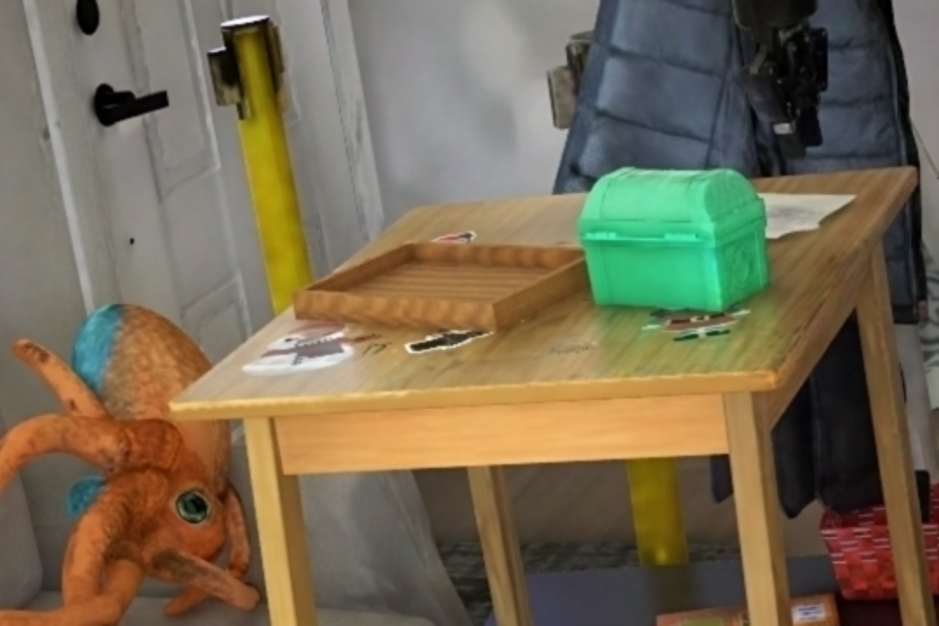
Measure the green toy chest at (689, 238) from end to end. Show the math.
Physical size ~ 15.4 cm
Edges: (577, 237), (764, 240)
Size in the image = sqrt((764 - 577)**2 + (240 - 237)**2) = 187 px
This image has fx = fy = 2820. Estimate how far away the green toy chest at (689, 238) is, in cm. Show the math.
Depth = focal length * physical size / size in the image = 2820 * 15.4 / 187 = 232.2 cm
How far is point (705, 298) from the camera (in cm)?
228.2
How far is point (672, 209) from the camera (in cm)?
228.3
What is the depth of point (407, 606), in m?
3.38
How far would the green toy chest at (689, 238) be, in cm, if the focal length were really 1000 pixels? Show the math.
Depth = focal length * physical size / size in the image = 1000 * 15.4 / 187 = 82.4 cm
